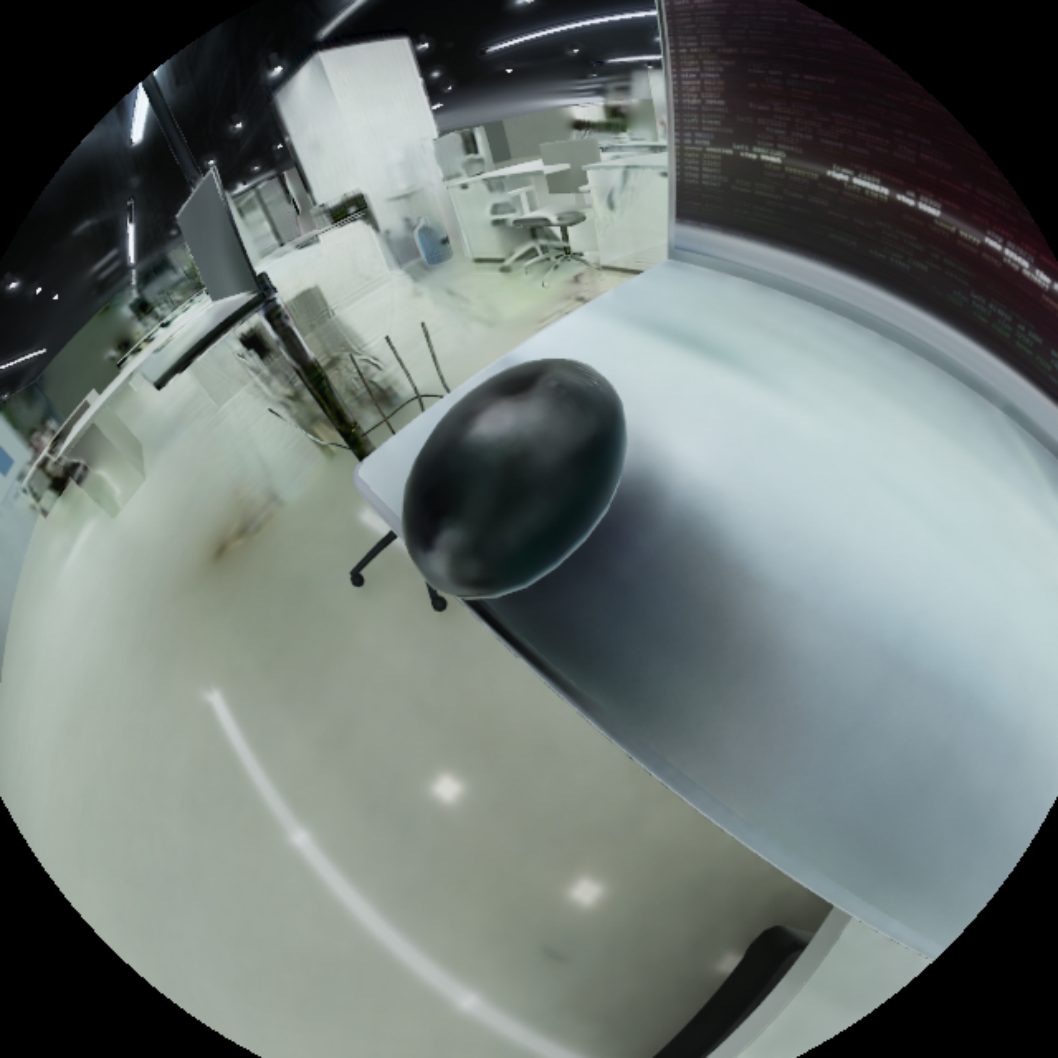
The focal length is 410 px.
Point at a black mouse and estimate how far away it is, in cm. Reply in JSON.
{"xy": [566, 462], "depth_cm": 9.0}
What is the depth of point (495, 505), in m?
0.086
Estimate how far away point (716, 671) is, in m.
0.082
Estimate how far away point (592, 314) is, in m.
0.176
